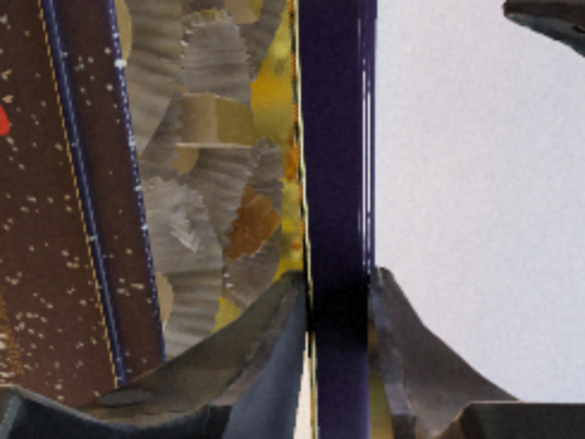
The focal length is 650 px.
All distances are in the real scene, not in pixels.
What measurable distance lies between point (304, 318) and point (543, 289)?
678 millimetres

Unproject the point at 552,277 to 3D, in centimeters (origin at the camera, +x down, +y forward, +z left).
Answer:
(7.0, 74.2, -31.2)

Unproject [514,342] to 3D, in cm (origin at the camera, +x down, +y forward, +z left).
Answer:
(15.4, 78.0, -27.9)

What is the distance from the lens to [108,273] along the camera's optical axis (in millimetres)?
135

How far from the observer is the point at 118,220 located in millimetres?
128

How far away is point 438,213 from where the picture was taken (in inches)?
29.74

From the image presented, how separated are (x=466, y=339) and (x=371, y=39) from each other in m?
0.735

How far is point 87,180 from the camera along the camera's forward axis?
0.125 m

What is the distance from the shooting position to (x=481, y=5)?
673 millimetres

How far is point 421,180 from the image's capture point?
74.9 centimetres

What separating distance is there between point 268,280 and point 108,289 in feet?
0.527

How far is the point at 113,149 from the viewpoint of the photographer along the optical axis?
12.1 centimetres

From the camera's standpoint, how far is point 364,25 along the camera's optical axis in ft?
0.371

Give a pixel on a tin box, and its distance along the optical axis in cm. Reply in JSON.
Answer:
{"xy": [75, 266], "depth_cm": 13.7}
